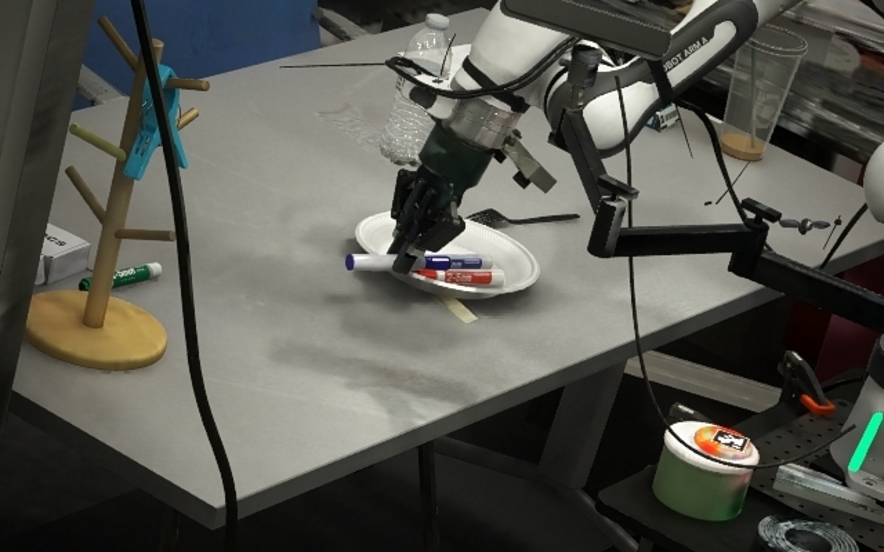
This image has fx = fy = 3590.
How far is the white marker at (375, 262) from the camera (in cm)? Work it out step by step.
Real size: about 5.6 cm
Edge pixels: (345, 262), (393, 262)
Size in the image = 393 - 345 = 48 px
Distance from the camera = focal length * real size / size in the image = 3590 * 5.6 / 48 = 418.8 cm
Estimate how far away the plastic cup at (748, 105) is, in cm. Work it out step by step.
Real size: about 18.7 cm
Edge pixels: (728, 155), (781, 27)
Size in the image = sqrt((781 - 728)^2 + (155 - 27)^2) = 139 px
Distance from the camera = focal length * real size / size in the image = 3590 * 18.7 / 139 = 483.0 cm
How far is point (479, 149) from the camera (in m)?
4.05
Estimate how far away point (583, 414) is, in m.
5.09
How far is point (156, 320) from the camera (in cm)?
393.7
